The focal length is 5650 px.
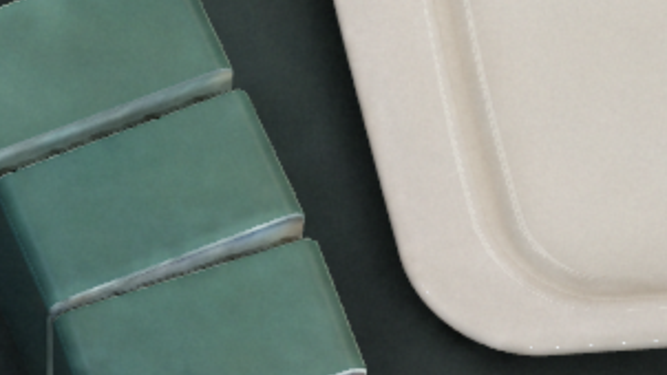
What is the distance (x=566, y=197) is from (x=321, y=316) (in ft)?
0.202

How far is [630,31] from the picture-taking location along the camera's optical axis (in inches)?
31.40

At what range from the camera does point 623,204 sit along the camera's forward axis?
0.787 m

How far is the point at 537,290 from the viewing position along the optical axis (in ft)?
2.520

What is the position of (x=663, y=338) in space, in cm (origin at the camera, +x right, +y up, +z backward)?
(4.5, -2.1, -76.6)

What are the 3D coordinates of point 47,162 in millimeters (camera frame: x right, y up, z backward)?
(-38, 3, -745)

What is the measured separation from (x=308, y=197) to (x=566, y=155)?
0.120 feet

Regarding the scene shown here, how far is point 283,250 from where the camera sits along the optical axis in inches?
29.20

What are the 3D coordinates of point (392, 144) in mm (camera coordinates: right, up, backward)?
(8, 6, -777)

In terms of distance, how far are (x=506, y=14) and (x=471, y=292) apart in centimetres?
5.0

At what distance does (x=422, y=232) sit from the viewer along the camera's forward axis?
0.771 m

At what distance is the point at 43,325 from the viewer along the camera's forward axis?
745 millimetres

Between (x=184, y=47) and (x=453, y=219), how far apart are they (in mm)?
47

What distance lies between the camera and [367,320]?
78.0cm

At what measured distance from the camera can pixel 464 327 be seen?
766mm

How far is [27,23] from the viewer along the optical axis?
75.4 cm

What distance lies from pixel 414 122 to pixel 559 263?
2.8 cm
